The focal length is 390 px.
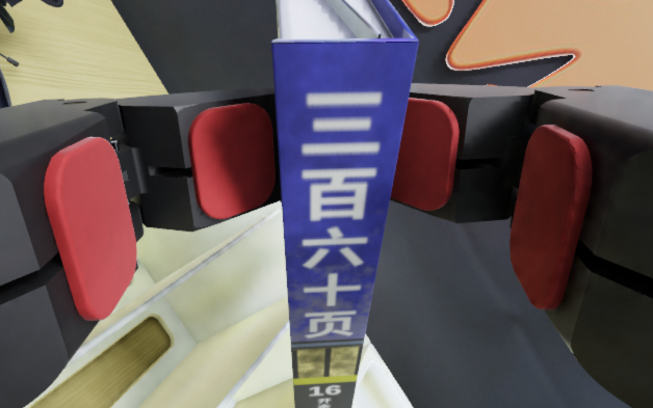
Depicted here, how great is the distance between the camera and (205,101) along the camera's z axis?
11.4 cm

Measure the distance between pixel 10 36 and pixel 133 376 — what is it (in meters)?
0.429

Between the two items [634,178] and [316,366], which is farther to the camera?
[316,366]

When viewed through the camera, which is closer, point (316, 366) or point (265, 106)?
point (265, 106)

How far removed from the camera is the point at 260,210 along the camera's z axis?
1.340ft

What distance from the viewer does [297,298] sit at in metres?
0.145

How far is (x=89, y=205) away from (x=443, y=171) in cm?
9.2

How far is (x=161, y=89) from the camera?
2.267 ft

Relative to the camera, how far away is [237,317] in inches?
17.44

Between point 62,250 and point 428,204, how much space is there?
0.098m

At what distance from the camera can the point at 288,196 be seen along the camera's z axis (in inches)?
4.39

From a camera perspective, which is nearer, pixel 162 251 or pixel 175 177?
pixel 175 177

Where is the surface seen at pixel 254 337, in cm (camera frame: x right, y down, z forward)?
(-6.7, 12.4, 35.9)

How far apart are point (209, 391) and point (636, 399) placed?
297mm

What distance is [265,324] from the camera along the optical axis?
377 mm

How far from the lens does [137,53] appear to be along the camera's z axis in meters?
0.683

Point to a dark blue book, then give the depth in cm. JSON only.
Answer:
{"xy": [327, 83], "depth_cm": 9.0}

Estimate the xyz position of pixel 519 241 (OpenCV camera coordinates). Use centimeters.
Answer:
(4.3, 0.8, 9.1)
